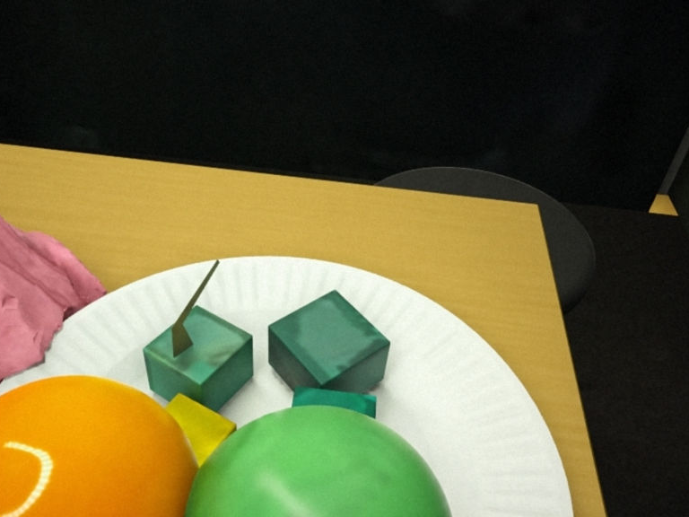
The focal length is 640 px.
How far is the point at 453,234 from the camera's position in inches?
15.42

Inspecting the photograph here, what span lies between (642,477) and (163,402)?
4.673 ft

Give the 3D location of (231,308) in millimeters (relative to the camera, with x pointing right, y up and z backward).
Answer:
(-56, -25, -314)

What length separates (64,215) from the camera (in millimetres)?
378

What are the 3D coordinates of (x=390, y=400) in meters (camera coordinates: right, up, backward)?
(0.020, -0.063, -0.288)

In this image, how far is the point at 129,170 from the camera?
16.60 inches

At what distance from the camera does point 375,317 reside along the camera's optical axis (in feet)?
1.03

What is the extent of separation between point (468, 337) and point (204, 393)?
12.4 cm

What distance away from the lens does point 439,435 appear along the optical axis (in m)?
0.27

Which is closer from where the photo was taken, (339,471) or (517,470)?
(339,471)

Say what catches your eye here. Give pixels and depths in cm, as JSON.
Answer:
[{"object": "green block", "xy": [302, 357], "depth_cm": 26.4}]

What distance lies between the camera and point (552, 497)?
0.781ft

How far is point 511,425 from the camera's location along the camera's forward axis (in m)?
0.27

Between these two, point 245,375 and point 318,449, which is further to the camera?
point 245,375

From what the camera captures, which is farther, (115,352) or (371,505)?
(115,352)

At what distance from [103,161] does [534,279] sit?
0.29 m

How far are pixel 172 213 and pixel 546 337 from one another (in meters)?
0.23

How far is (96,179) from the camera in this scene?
0.41m
